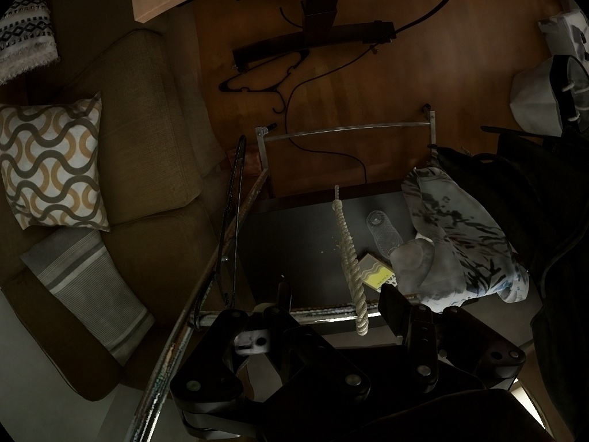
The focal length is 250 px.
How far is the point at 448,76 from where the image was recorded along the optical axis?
831 mm

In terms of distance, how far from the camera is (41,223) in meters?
0.49

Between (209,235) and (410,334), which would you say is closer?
(410,334)

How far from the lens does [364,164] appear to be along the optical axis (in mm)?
1049

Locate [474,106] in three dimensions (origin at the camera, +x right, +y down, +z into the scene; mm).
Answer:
(874, -556, 874)

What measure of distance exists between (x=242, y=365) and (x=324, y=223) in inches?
23.33

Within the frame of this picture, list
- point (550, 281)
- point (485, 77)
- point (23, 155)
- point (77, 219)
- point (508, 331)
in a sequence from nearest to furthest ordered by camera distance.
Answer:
point (550, 281) → point (23, 155) → point (77, 219) → point (485, 77) → point (508, 331)

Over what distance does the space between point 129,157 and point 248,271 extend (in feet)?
1.68

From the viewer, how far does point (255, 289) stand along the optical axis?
2.633ft

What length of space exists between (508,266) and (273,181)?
3.202 ft

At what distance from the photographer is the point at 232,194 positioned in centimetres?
38.1

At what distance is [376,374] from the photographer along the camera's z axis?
0.236 feet

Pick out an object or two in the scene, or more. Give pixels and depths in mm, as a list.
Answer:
- gray striped pillow (114, 322): 754 mm
- hanger (305, 54): 846 mm
- clear bottle (375, 224): 599 mm
- white patterned cloth (451, 266): 272 mm
- wavy patterned pillow (68, 147): 459 mm
- white rope (352, 280): 274 mm

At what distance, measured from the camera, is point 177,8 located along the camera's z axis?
24.35 inches

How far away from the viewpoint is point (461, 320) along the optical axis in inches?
3.89

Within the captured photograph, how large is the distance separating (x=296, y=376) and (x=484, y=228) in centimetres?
38.1

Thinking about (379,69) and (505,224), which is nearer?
(505,224)

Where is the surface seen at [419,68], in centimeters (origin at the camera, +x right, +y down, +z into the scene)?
(54.5, -66.8, 83.4)
